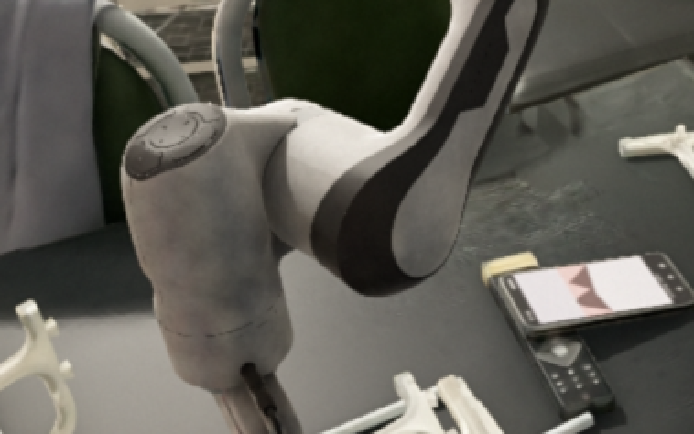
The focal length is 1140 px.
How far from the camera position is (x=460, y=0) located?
74.3 cm

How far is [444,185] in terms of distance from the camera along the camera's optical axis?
0.71 meters

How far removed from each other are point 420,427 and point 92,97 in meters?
0.50

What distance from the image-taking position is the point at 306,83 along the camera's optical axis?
1.26 meters

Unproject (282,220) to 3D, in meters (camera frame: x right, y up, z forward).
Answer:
(-0.042, -0.002, 0.751)

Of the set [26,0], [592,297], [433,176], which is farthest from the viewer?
[26,0]

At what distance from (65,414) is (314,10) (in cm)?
52.5

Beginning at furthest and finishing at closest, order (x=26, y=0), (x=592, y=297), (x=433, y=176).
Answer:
(x=26, y=0) > (x=592, y=297) > (x=433, y=176)

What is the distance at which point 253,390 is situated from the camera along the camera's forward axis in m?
0.75

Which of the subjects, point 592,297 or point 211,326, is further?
point 592,297

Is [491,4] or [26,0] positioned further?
[26,0]

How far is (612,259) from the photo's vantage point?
1008mm

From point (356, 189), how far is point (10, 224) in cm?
59.6

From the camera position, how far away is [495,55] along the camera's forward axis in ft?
2.41

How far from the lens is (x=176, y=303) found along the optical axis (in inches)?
29.43

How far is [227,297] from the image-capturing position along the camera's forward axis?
2.438 ft

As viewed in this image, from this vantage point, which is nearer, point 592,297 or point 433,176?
point 433,176

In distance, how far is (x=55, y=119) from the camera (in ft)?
3.71

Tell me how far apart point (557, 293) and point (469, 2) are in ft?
1.06

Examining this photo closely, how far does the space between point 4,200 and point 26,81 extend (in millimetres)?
131

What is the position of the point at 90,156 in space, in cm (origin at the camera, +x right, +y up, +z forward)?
(-25.9, 6.1, 116.0)

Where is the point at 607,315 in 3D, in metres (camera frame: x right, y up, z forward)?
(0.214, -0.081, 0.948)

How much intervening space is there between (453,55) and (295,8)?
511 mm
